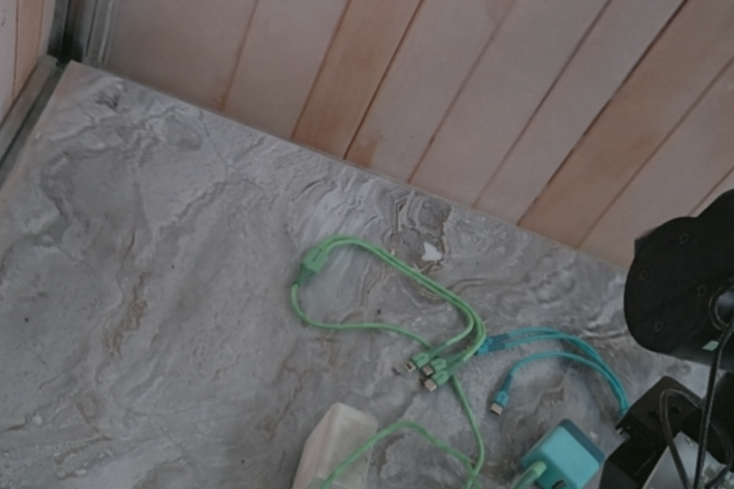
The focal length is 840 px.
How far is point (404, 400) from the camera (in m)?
0.60
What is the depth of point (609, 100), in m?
0.73
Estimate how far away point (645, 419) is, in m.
0.42
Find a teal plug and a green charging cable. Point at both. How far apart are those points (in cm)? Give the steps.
Teal plug: at (549, 464), depth ≈ 57.7 cm
Green charging cable: at (306, 265), depth ≈ 62.5 cm
Offset in the image plane ≈ 21.8 cm
Depth offset = 62.5 - 57.7 = 4.8 cm
Total distance = √(offset in the image plane² + depth offset²) = √(21.8² + 4.8²) = 22.3 cm
